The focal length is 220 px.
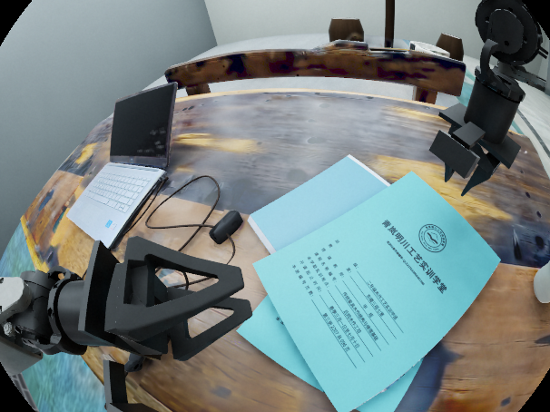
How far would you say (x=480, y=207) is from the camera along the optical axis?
271 millimetres

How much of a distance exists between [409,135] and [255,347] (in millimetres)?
484

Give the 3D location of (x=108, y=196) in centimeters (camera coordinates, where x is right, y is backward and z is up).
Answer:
(-41.6, -43.8, 2.3)

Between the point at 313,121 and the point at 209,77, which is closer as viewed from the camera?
the point at 313,121

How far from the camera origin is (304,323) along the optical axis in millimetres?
214

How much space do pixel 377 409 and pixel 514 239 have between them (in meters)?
0.36

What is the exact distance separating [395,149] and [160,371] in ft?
1.80

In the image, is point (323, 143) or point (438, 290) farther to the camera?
point (323, 143)

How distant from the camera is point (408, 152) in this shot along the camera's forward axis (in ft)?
1.23

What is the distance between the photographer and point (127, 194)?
1.389ft

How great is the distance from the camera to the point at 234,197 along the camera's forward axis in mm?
386

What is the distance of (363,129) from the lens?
1.424 ft

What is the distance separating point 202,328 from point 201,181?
28.5 cm

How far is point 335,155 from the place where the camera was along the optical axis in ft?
1.32

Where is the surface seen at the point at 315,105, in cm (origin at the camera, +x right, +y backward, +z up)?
(10.2, -51.2, 25.5)

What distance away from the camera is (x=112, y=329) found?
8.1 centimetres

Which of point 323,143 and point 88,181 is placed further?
point 88,181

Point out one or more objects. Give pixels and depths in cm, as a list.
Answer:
- laptop (132, 123): 49.9 cm
- charger cord (230, 219): 32.5 cm
- teal booklet (386, 312): 20.2 cm
